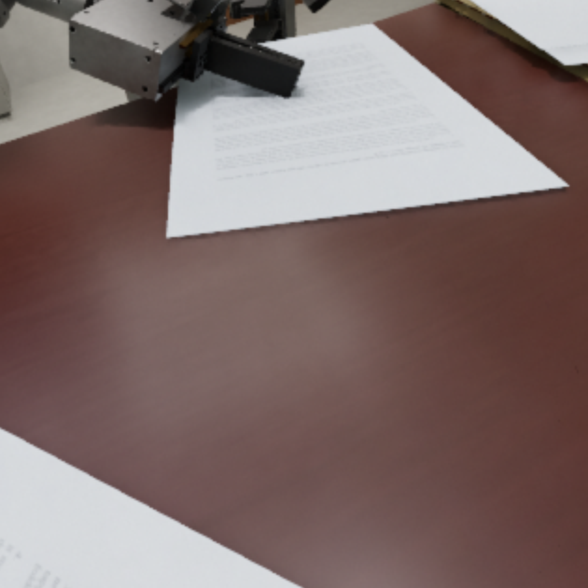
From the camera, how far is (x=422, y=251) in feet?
0.807

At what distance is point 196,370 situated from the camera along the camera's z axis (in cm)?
20.2

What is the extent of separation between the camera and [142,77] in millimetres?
296

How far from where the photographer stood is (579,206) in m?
0.265

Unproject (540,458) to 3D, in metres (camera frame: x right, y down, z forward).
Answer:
(0.069, 0.042, 0.189)

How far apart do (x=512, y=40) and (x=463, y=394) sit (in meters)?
0.342

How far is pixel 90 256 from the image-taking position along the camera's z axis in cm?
24.4

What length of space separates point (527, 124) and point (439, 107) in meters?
0.051

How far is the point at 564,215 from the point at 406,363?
122 millimetres

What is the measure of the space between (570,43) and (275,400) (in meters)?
0.346

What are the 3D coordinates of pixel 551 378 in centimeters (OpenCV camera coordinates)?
(8.3, 2.0, 20.6)

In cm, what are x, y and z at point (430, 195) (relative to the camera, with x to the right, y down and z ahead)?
(6.8, -6.1, 26.9)

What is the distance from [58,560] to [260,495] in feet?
0.220

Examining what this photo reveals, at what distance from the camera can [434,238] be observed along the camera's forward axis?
9.91 inches

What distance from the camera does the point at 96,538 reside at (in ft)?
0.534

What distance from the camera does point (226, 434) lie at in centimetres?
18.7

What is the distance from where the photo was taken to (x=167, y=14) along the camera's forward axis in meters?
0.308
